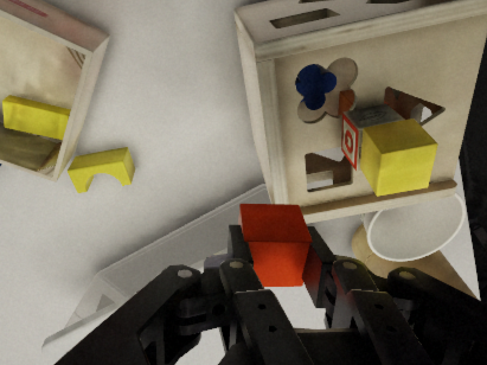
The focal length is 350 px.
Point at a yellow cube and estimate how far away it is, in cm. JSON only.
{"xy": [386, 146], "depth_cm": 18.7}
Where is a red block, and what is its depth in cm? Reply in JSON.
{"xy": [283, 263], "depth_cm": 15.6}
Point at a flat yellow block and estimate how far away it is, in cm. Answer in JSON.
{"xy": [33, 121], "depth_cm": 33.7}
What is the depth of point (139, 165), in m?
0.394
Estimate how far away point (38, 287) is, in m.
0.503
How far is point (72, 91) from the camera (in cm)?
33.8
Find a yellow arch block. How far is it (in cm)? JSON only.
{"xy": [79, 168], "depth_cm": 35.7}
